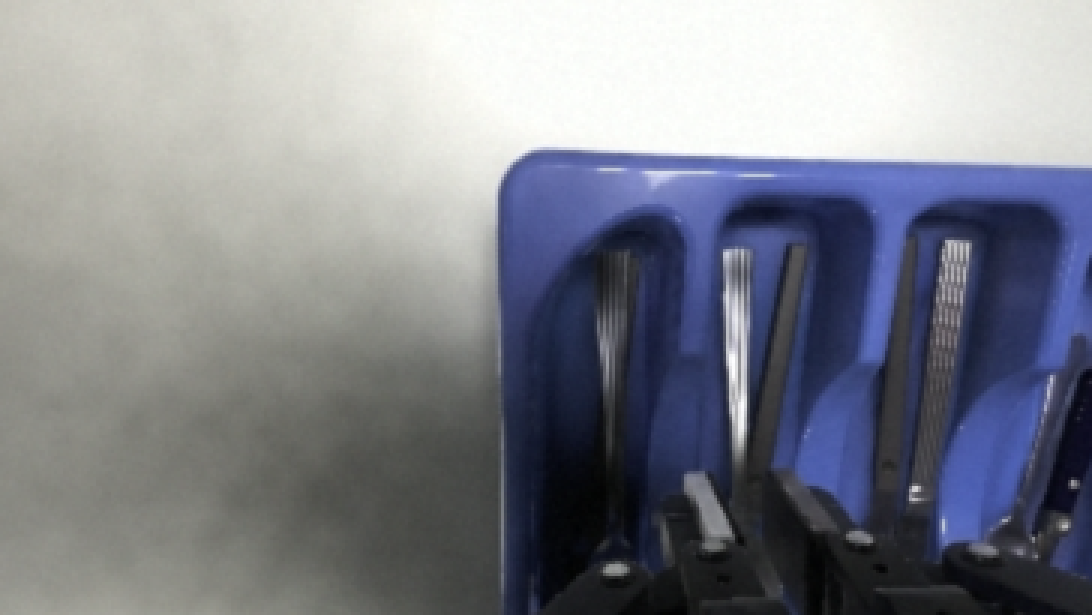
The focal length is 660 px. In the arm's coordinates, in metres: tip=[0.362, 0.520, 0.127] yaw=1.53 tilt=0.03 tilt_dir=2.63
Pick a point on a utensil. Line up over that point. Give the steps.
Utensil: at (790, 304)
Spot straight below the gripper: (675, 395)
Gap right in the picture ≈ 0.050 m
Gap up in the picture ≈ 0.034 m
Picture right, in the arm's axes = (cos(yaw), sin(yaw)) = (cos(1.53), sin(1.53)) = (0.041, 0.999)
Picture up, in the arm's axes = (-sin(yaw), cos(yaw)) = (-0.999, 0.041)
Move = gap right · picture right + gap up · picture up = 0.050 · (0.041, 0.999) + 0.034 · (-0.999, 0.041) = (-0.032, 0.051) m
Goal = tip + move = (0.362, 0.520) + (-0.032, 0.051) = (0.330, 0.571) m
Length of the move = √((-0.032)² + 0.051²) = 0.060 m
Already lined up (within 0.02 m)? 0.060 ≥ 0.02, so no
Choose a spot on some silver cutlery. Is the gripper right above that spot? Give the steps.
Silver cutlery: at (616, 343)
Spot straight below the gripper: (675, 395)
Gap right in the picture ≈ -0.024 m
Gap up in the picture ≈ 0.022 m
Picture right, in the arm's axes = (cos(yaw), sin(yaw)) = (cos(1.53), sin(1.53)) = (0.041, 0.999)
Picture up, in the arm's axes = (-sin(yaw), cos(yaw)) = (-0.999, 0.041)
Move = gap right · picture right + gap up · picture up = -0.024 · (0.041, 0.999) + 0.022 · (-0.999, 0.041) = (-0.023, -0.023) m
Goal = tip + move = (0.362, 0.520) + (-0.023, -0.023) = (0.339, 0.497) m
Length of the move = √((-0.023)² + (-0.023)²) = 0.033 m
Lined up (within 0.02 m)? 0.033 ≥ 0.02, so no
